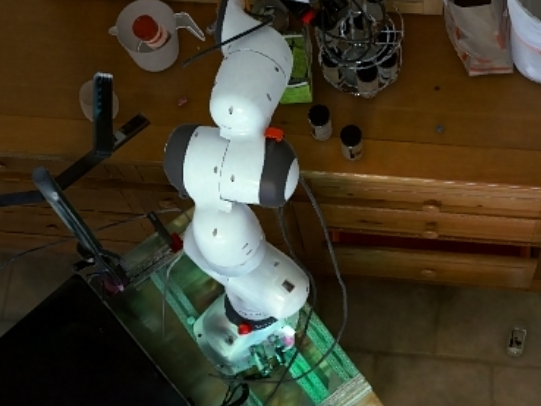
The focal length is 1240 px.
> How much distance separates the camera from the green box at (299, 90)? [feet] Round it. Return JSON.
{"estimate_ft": 9}
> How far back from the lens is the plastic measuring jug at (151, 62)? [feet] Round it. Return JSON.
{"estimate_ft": 9}
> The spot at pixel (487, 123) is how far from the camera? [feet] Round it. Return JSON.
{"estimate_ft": 9}
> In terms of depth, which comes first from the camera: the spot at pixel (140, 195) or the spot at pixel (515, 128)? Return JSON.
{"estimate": "spot at pixel (515, 128)"}
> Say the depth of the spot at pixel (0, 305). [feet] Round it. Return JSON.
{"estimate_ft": 12}
